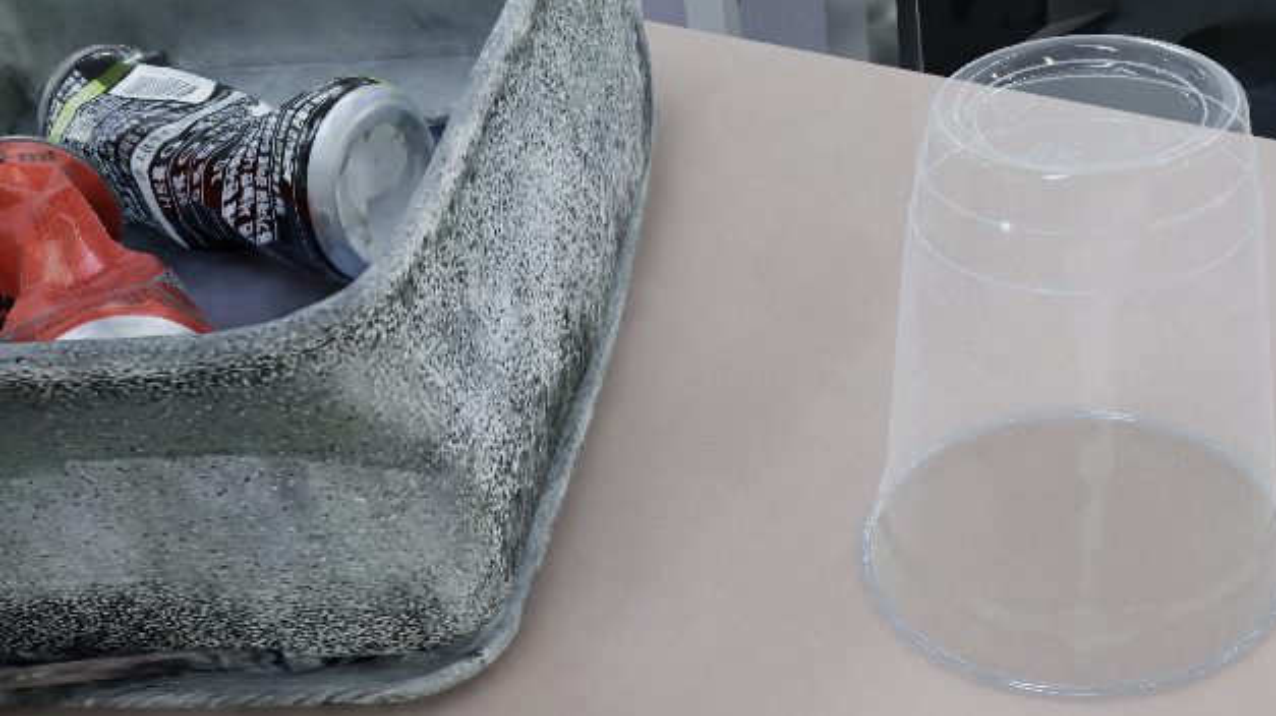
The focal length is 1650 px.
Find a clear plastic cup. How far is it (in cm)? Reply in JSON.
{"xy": [996, 529], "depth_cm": 31.4}
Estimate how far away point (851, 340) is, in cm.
42.9
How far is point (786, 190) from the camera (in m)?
0.49
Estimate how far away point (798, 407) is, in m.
0.41
